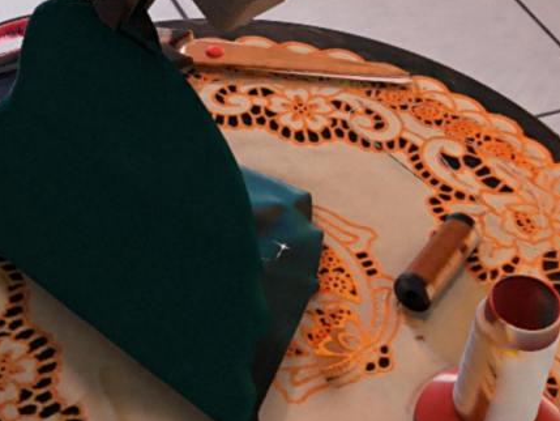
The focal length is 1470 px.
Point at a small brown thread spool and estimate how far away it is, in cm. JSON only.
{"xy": [461, 241], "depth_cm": 77.1}
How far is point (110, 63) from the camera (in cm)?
68.2
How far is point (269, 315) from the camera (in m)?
0.66
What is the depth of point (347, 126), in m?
0.86
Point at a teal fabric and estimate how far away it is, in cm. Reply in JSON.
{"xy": [191, 300], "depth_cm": 67.5}
